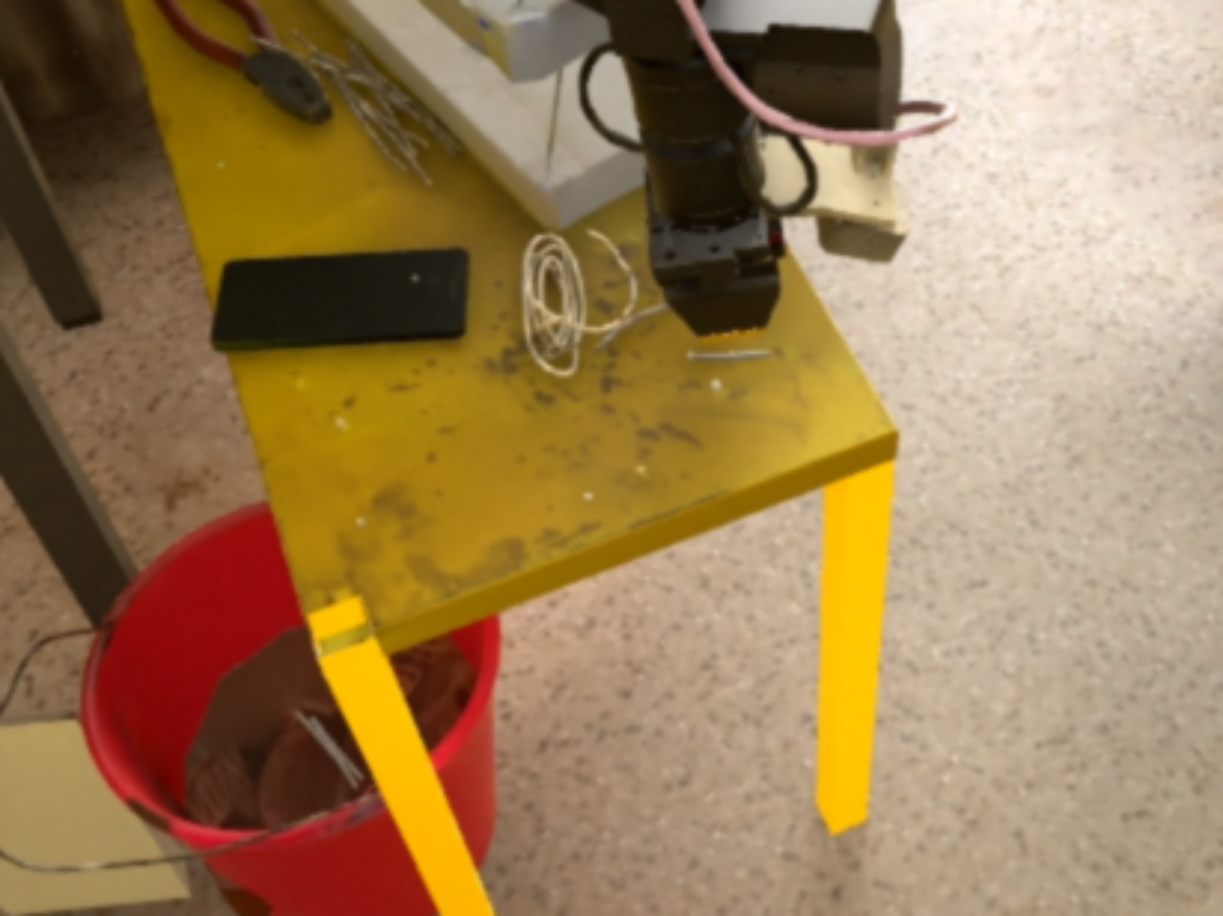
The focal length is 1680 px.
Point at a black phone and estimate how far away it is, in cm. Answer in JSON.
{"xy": [322, 310], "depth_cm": 97.5}
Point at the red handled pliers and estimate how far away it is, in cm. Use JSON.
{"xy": [287, 72], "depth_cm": 109.9}
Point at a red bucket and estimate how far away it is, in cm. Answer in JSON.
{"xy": [156, 670], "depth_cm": 118.7}
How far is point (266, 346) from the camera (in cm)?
96.2
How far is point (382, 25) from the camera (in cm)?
109.4
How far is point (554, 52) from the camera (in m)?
0.925
